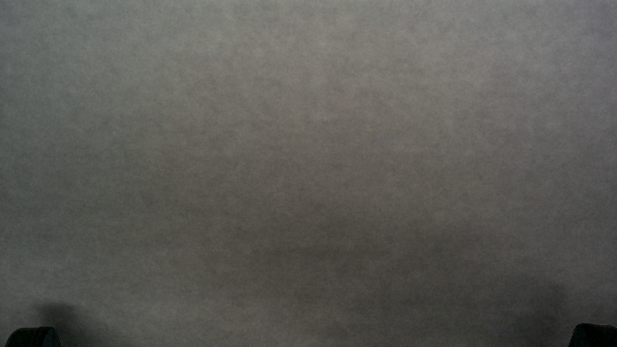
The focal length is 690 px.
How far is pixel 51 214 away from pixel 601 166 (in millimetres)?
83

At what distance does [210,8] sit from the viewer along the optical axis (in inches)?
3.36

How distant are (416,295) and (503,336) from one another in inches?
0.79

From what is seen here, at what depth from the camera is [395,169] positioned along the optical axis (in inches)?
3.96

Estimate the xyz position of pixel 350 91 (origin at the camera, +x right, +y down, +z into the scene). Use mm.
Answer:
(6, -11, 93)

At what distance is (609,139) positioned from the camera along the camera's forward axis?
0.320 ft

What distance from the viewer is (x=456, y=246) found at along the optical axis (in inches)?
4.34

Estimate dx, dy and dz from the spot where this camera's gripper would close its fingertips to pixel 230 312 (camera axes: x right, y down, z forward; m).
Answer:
(-0.014, 0.000, -0.009)

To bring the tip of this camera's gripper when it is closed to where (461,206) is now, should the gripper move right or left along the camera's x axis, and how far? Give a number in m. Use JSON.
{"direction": "right", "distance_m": 0.022}

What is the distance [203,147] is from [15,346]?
44 millimetres

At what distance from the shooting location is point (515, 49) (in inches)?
3.50

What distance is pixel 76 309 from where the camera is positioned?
0.119 m

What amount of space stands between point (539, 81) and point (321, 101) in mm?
29

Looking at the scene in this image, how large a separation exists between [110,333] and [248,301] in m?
0.027

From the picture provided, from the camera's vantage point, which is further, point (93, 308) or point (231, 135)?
point (93, 308)

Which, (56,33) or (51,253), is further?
(51,253)

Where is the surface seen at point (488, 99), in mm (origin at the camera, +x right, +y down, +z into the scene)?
(25, -10, 94)

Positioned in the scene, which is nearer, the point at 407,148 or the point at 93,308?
the point at 407,148

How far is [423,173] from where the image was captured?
0.101 metres

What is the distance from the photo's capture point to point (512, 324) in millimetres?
122

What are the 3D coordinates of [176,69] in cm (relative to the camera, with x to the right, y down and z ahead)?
(-1.7, -1.4, 9.1)

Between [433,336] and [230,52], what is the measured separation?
2.58 inches

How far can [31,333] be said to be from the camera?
109mm

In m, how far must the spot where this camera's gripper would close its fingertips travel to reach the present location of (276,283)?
0.015
